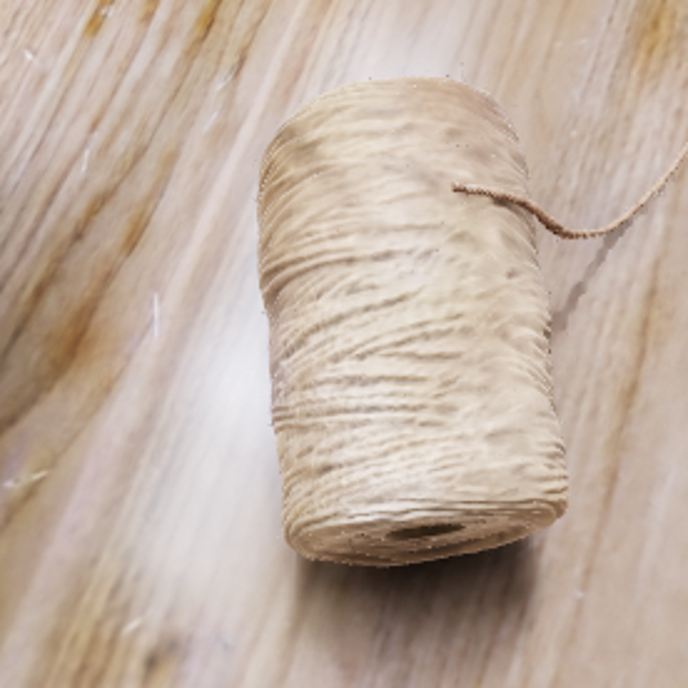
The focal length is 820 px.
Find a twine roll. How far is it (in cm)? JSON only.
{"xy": [437, 437], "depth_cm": 16.6}
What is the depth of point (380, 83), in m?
0.187
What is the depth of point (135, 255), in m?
0.256
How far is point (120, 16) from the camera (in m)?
0.278
